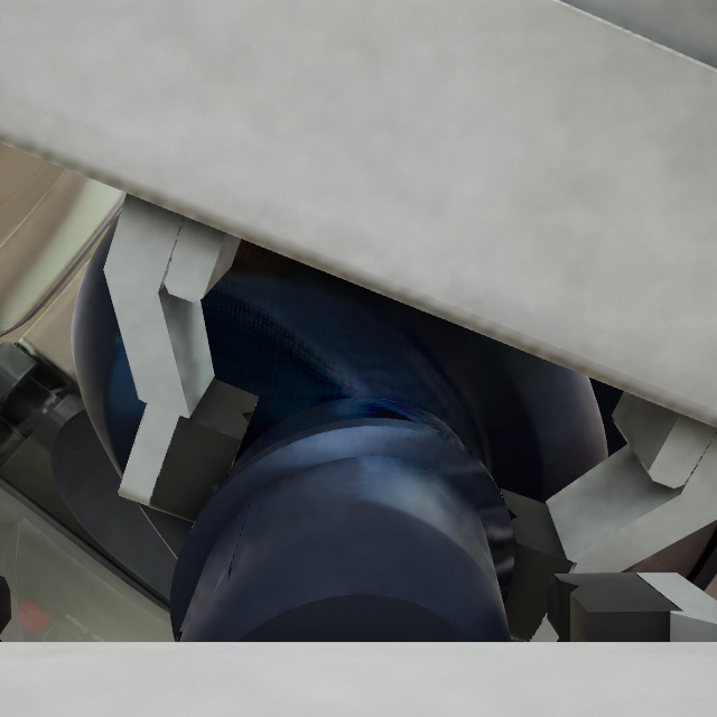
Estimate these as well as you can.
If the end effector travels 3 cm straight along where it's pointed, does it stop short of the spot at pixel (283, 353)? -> Yep.
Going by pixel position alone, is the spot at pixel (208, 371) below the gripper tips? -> Nope.
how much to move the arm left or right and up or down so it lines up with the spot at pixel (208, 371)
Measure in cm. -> 1.4 cm left and 3.1 cm up, roughly.
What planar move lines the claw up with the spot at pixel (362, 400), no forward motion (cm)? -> Go 1.0 cm right and 2.6 cm up.
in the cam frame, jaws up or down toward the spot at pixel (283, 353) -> Shift up, then it points at the spot at pixel (283, 353).
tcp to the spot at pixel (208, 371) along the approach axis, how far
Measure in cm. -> Around 3.1 cm to go.
